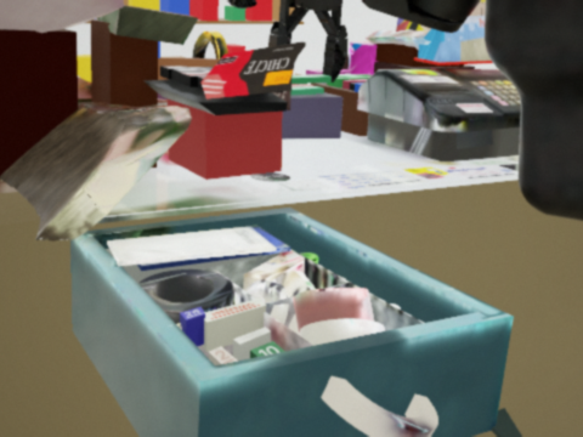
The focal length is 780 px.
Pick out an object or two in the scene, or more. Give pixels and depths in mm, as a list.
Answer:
- black cash register (463,125): 1110 mm
- crumpled packet (109,158): 759 mm

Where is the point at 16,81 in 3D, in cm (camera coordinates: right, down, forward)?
(-30.6, -15.2, 87.5)

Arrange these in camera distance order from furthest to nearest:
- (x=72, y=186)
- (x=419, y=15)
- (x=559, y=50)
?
(x=72, y=186)
(x=559, y=50)
(x=419, y=15)

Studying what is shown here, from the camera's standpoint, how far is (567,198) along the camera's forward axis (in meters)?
0.70

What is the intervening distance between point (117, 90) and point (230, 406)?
53.9 centimetres

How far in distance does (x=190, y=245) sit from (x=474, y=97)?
1.957ft

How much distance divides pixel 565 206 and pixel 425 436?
0.28 metres

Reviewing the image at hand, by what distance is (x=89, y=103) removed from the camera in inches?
36.64

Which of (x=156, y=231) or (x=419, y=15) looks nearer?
(x=419, y=15)

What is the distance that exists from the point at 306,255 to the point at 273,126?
187 millimetres

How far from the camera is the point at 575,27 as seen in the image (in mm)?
626

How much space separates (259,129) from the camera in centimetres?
91.2

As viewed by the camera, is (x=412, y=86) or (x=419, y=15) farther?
(x=412, y=86)

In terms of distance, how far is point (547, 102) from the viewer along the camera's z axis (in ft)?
2.28

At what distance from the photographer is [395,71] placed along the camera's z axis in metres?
1.20

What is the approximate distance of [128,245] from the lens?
0.75 m

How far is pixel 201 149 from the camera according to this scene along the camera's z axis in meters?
0.89

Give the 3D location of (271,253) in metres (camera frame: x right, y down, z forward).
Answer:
(-0.020, 0.034, 0.769)
